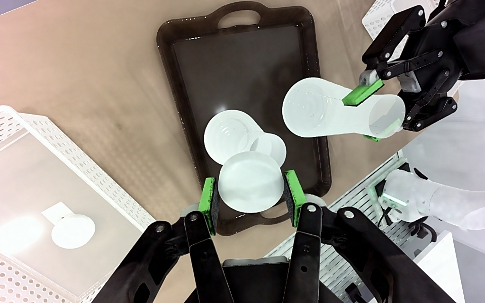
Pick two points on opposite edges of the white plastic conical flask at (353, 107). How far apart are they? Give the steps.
Real size ≈ 16.4 cm
Opposite edges: (282, 107), (405, 108)
Size in pixels = sqrt((405 - 282)^2 + (108 - 107)^2) = 123 px
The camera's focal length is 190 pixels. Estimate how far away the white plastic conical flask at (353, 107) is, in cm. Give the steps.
Depth = focal length * real size / size in pixels = 190 * 16.4 / 123 = 25.3 cm
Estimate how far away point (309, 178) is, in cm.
45.7
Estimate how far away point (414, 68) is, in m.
0.205
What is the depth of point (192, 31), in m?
0.318
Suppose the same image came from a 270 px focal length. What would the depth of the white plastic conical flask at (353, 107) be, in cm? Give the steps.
Depth = focal length * real size / size in pixels = 270 * 16.4 / 123 = 36.0 cm
